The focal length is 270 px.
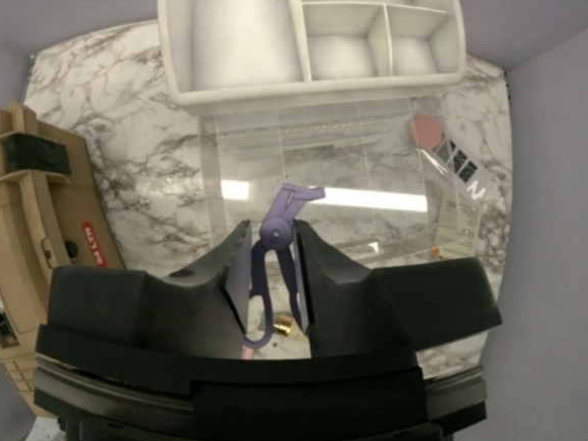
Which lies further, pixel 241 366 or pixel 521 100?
pixel 521 100

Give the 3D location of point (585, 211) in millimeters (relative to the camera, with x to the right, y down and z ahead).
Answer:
(489, -2, 258)

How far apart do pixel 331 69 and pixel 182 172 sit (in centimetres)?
29.1

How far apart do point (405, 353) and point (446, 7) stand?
24.9 cm

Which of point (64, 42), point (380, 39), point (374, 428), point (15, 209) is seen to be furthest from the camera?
point (64, 42)

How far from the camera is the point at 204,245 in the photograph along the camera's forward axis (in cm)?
40.1

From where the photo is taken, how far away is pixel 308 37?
0.186 meters

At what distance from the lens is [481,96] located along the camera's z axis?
398 millimetres

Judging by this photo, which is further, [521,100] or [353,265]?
[521,100]

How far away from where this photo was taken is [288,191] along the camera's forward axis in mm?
148

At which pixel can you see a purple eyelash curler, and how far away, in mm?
(277,218), 145 mm

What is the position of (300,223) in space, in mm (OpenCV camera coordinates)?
(3, 1, 138)

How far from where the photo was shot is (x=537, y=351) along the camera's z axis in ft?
1.051

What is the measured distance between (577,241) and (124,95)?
0.835m

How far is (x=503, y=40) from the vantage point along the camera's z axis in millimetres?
311

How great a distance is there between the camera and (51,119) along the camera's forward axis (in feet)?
1.204

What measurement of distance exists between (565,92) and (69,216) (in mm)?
851

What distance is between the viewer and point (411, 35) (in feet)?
0.607
